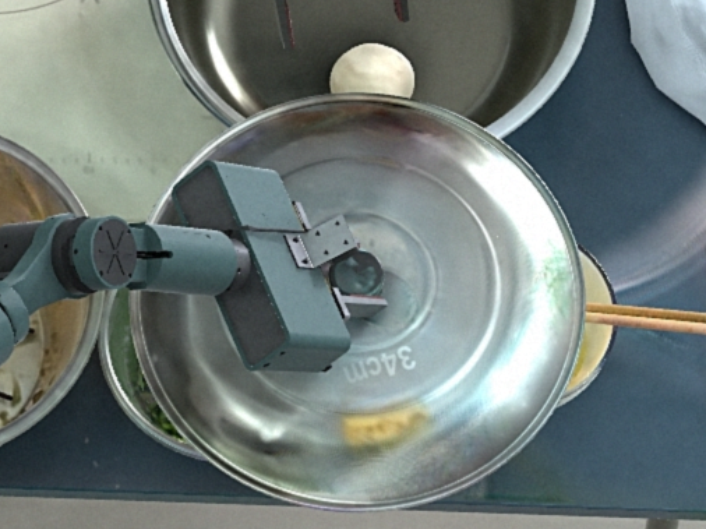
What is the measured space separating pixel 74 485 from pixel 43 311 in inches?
5.63

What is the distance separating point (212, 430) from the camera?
4.209 metres

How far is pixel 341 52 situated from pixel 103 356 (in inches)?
13.74

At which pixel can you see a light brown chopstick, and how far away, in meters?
(629,320), 4.365 meters

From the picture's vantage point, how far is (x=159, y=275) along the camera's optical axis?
4.012m

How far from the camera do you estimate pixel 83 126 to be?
4.516 metres

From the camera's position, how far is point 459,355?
421.4 cm

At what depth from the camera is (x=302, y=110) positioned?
14.168 ft

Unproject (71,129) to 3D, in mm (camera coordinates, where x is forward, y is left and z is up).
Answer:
(4515, 219, 105)

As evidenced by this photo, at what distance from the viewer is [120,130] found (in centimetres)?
451.5

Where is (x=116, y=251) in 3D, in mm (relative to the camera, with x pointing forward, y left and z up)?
(3991, 163, 9)

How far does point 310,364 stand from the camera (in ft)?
13.509

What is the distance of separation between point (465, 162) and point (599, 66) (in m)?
0.294

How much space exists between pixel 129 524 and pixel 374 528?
0.726 feet

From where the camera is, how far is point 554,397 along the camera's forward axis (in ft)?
13.890
